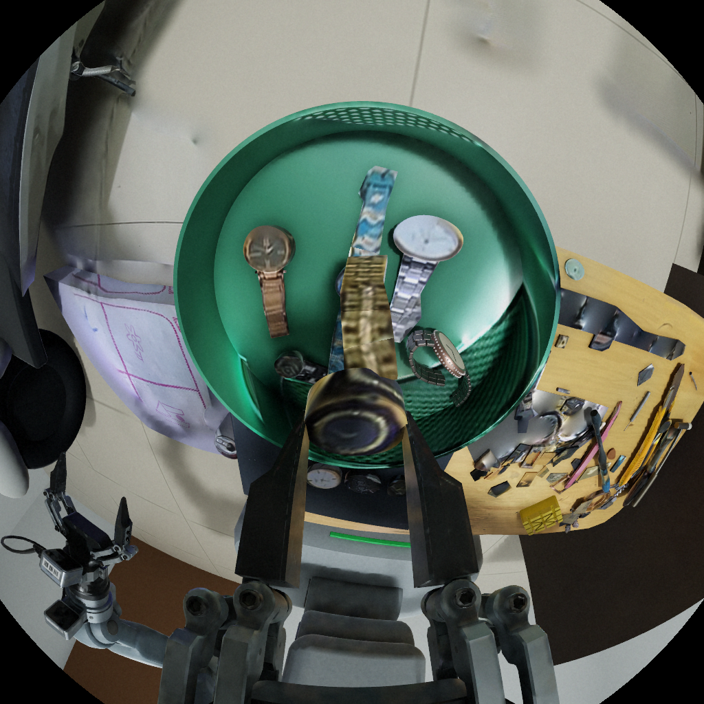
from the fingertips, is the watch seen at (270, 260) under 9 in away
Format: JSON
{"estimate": true}
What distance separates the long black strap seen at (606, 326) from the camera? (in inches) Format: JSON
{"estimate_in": 7.8}
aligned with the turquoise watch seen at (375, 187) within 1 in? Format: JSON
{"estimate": false}
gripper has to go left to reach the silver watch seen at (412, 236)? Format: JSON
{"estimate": false}
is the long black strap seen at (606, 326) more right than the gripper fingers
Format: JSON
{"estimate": true}
